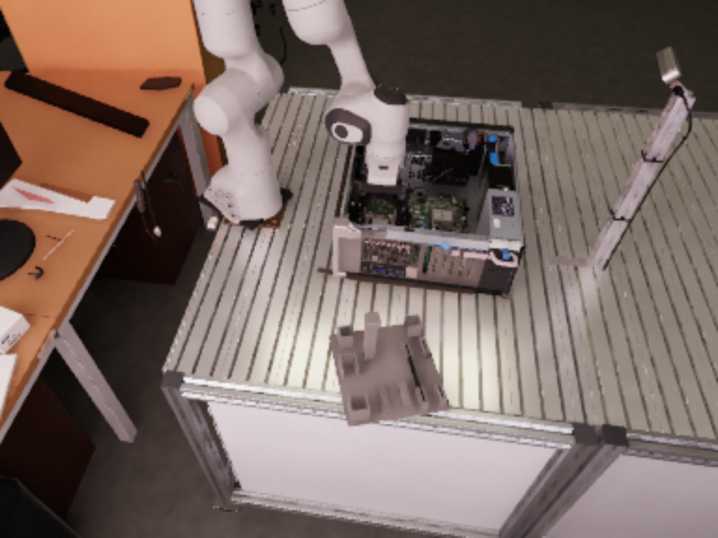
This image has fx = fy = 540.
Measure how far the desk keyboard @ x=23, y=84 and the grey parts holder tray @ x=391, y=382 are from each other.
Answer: It comes to 187 cm.
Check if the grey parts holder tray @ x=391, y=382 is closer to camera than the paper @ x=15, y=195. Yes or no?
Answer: yes
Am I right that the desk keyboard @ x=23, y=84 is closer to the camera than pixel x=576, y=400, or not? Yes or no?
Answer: no
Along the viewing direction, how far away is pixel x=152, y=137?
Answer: Close to 183 cm.
